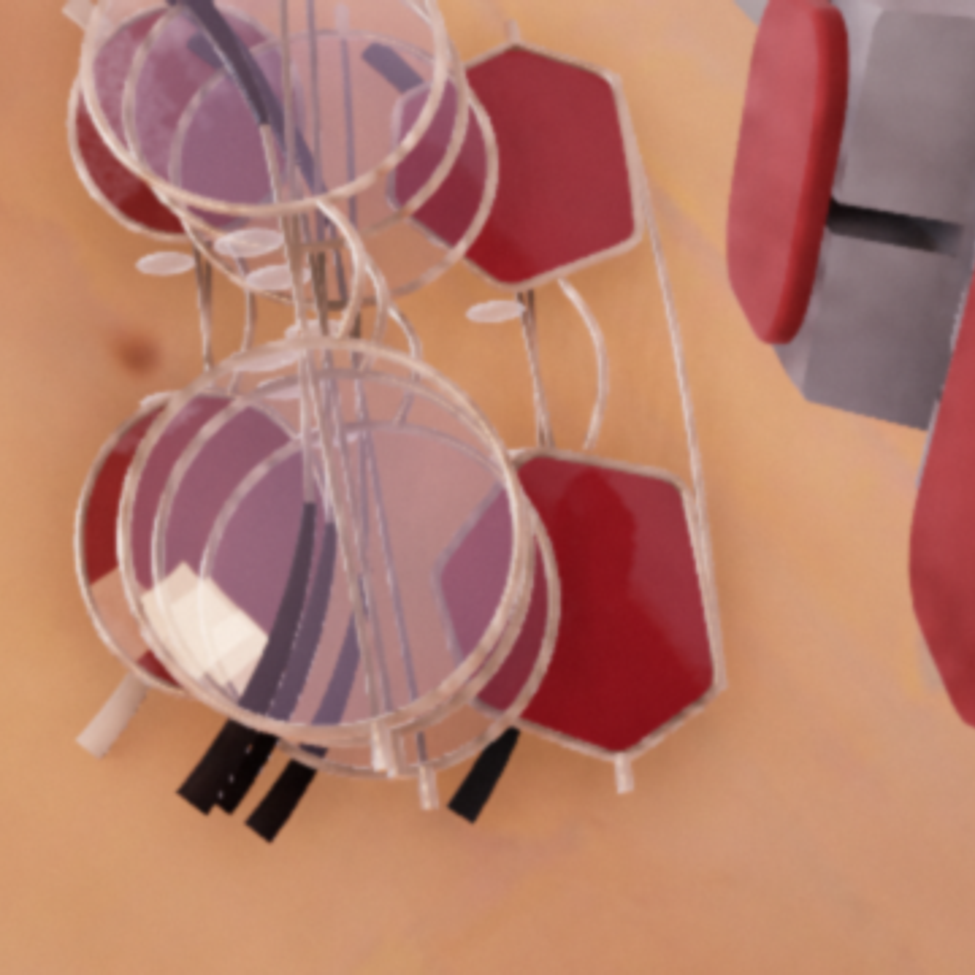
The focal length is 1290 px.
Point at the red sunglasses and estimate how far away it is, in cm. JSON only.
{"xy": [618, 602], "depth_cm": 19.2}
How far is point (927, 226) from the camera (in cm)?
11.1
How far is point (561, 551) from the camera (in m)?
0.193
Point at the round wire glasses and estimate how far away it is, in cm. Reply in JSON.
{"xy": [304, 591], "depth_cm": 15.6}
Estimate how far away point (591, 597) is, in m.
0.192
